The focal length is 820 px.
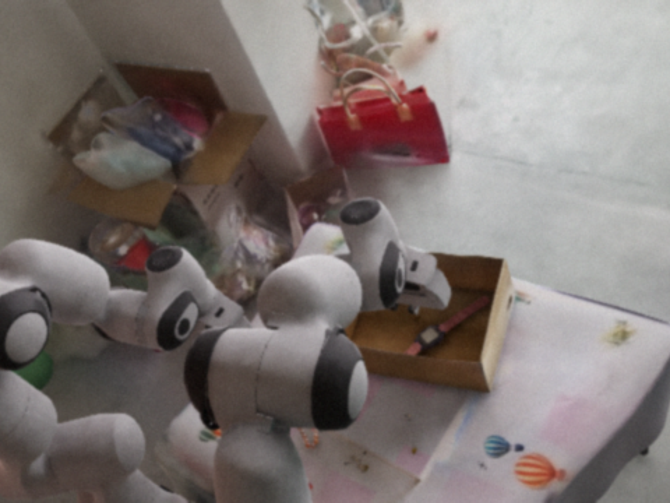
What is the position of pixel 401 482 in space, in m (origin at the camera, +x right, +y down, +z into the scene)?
(0.121, 0.420, 1.498)

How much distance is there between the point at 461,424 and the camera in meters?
1.531

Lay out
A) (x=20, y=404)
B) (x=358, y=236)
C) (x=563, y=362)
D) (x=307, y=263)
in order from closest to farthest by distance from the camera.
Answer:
(x=307, y=263) < (x=20, y=404) < (x=358, y=236) < (x=563, y=362)

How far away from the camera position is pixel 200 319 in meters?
1.518

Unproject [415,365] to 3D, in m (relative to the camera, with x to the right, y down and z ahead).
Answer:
(0.151, 0.214, 1.549)

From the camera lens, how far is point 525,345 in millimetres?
1592

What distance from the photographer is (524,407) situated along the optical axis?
151.4 cm

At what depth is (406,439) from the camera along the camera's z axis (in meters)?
1.546

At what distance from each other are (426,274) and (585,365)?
0.382 meters

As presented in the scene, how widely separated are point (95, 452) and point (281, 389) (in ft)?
1.620

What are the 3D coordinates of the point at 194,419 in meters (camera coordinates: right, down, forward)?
(-0.292, 0.351, 1.710)

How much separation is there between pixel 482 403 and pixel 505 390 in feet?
0.165

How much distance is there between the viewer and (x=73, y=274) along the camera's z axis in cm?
118.3

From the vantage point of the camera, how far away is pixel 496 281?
165.2cm

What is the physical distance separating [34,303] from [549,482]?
2.963ft

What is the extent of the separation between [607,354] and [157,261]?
842mm

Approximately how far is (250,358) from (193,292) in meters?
0.569

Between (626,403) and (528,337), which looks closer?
(626,403)

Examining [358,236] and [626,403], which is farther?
[626,403]

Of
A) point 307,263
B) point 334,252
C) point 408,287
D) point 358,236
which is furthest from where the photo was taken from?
point 334,252

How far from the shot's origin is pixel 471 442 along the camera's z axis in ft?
4.933

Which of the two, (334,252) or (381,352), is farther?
(334,252)

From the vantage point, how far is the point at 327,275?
3.314ft
